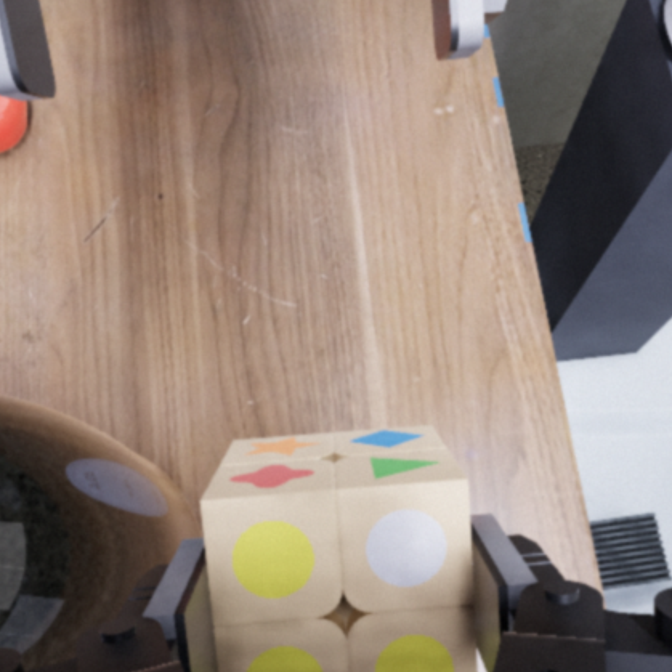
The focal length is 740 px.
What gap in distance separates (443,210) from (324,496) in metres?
0.379

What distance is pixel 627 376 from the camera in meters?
0.949

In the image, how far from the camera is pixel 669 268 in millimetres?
723

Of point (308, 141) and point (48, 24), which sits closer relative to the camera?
point (308, 141)

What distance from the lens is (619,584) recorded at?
843mm

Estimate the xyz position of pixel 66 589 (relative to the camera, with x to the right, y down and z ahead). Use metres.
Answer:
(-0.094, 0.088, 0.258)

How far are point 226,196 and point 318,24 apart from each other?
0.151 metres

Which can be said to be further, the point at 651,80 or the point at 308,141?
the point at 651,80

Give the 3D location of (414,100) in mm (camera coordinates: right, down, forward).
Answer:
(54, -161, 522)

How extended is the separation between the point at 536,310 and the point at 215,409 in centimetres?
20.6

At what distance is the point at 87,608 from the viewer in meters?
0.269

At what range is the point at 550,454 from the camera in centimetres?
42.7

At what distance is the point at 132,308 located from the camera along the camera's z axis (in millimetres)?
469

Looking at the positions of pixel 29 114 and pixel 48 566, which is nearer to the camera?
pixel 48 566

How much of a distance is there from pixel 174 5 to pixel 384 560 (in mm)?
520

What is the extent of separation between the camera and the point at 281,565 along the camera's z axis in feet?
0.442

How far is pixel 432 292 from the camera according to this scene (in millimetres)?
468
